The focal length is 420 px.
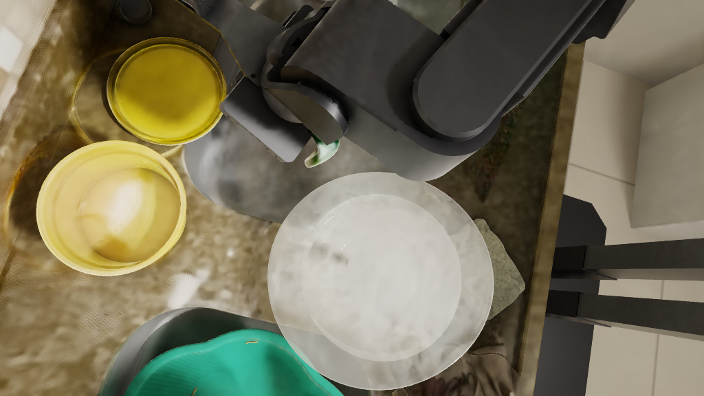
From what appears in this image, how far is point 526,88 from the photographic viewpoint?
0.22 m

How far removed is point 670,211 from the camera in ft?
4.65

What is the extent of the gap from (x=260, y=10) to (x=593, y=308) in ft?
2.48

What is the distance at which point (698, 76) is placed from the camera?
1461 mm

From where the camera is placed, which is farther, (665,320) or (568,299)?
(568,299)

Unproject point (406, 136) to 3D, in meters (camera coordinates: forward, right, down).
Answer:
(0.207, 0.027, -0.030)

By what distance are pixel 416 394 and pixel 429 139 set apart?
32.9cm

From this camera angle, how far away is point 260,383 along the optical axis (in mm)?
518

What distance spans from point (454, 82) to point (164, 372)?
0.45m

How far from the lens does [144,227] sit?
400 mm

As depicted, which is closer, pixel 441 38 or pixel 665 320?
pixel 441 38

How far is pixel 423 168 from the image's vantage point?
0.23 metres

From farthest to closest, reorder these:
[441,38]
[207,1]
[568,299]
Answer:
[568,299], [207,1], [441,38]

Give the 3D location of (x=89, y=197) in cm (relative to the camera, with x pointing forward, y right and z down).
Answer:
(39.1, -24.5, 0.0)

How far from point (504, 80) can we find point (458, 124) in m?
0.04

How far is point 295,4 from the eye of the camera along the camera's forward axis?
0.41 metres

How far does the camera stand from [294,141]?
0.32m

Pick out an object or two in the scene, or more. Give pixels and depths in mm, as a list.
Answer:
- translucent white plate (372, 320): 411 mm
- yellow tub lid (139, 92): 435 mm
